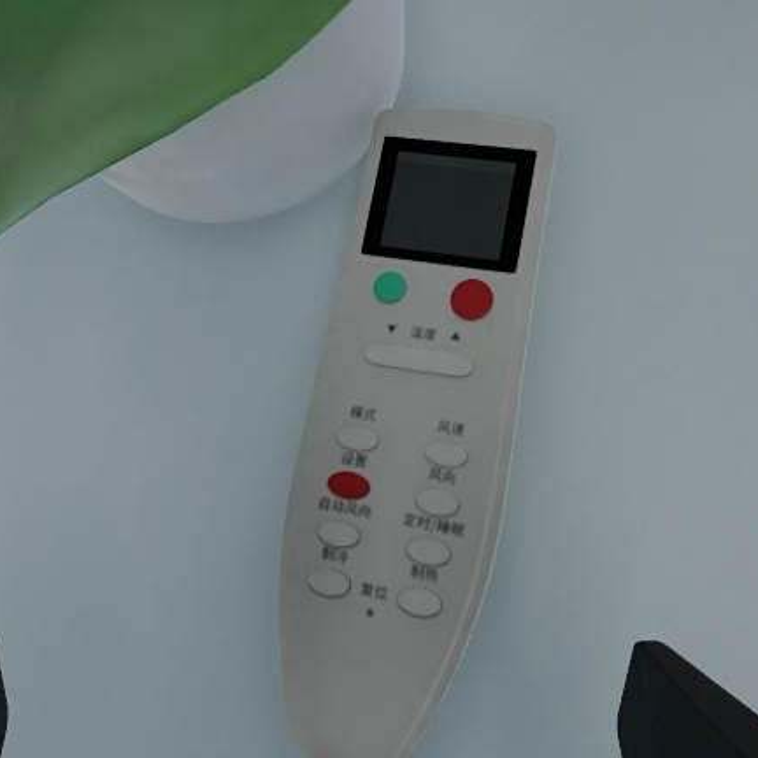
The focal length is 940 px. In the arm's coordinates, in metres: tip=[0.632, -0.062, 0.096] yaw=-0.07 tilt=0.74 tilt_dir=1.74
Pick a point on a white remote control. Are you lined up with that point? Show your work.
White remote control: at (376, 546)
Spot straight below the gripper: (392, 645)
Offset right in the picture ≈ -0.002 m
Offset up in the picture ≈ 0.018 m
Picture right, in the arm's axes = (cos(yaw), sin(yaw)) = (cos(-0.07), sin(-0.07)) = (0.998, -0.070)
Picture up, in the arm's axes = (-sin(yaw), cos(yaw)) = (0.070, 0.998)
Move = offset right × picture right + offset up × picture up = -0.002 × (0.998, -0.070) + 0.018 × (0.070, 0.998) = (-0.001, 0.018) m
Target = tip + move = (0.632, -0.062) + (-0.001, 0.018) = (0.631, -0.044) m
Length of the move = √((-0.001)² + 0.018²) = 0.018 m
Lined up (within 0.02 m)? 0.018 < 0.02, so yes
